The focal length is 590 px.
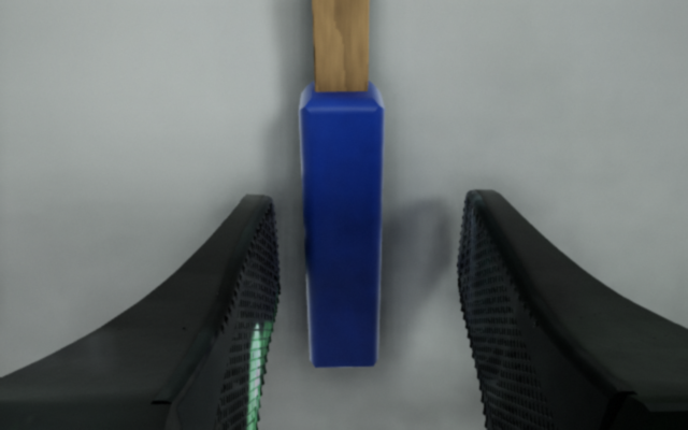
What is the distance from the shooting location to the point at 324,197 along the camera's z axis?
114 mm

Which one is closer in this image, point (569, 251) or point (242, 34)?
point (242, 34)

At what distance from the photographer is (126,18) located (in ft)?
0.388

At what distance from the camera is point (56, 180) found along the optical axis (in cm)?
13.2

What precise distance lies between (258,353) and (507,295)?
0.149ft

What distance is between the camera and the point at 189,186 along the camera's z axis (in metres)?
0.133

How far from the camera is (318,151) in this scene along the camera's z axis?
109 mm

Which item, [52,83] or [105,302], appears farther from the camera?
[105,302]

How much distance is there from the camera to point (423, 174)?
0.133 metres

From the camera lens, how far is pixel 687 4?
12.0 cm

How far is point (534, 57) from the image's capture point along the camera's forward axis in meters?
0.123

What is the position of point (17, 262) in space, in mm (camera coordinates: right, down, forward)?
(-78, 11, 140)

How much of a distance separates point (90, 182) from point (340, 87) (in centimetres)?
6.3

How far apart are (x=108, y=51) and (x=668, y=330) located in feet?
0.366

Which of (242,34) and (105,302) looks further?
(105,302)

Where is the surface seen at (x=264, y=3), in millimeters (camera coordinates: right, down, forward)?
(-16, -42, 118)

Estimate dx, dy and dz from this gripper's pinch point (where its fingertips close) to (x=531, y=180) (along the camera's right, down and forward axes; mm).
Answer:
(38, -10, 9)

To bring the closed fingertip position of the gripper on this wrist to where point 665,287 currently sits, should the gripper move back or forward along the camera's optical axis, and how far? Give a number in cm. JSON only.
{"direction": "forward", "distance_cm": 2.2}

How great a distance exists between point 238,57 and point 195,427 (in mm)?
81

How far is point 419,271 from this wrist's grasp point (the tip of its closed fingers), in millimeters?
26

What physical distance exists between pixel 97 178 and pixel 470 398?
0.111 metres

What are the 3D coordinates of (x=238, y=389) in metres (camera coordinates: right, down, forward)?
(-0.016, 0.026, 0.087)

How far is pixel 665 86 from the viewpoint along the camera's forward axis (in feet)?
0.414

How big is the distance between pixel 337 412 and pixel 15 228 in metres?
0.093

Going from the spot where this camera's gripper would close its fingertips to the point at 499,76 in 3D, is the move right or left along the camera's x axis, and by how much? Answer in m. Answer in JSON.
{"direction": "right", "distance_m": 0.028}
